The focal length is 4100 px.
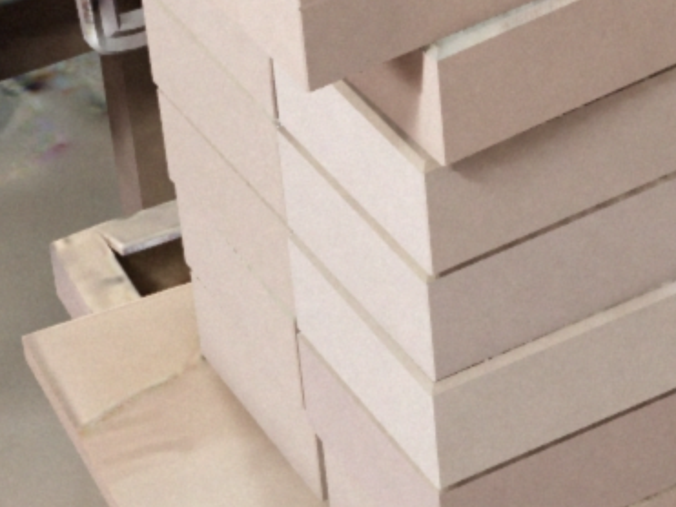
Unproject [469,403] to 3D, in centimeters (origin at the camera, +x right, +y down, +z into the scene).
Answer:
(5.6, 6.4, 175.1)

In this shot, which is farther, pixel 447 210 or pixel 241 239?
pixel 241 239

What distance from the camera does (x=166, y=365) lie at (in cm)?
203.0

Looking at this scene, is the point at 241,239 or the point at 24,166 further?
the point at 24,166

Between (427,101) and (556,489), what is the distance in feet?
0.773

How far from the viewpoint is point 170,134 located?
1.933 meters

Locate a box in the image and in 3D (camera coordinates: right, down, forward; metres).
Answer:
(483, 206), at (0.060, -0.019, 1.696)

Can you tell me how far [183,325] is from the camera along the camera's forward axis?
2.053 m

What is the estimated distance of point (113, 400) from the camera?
6.604 ft

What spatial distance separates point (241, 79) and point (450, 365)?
173mm

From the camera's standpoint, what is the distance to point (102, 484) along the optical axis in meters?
1.974

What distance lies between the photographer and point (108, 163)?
344.4 cm

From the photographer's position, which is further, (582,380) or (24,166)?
(24,166)

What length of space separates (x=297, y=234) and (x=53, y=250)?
332mm

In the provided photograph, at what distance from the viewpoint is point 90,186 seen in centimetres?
342.0

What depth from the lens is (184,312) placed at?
2.060 m

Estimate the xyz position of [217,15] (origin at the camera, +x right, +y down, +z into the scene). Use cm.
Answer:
(-5.3, -10.5, 181.4)

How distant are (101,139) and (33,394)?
1.069 ft
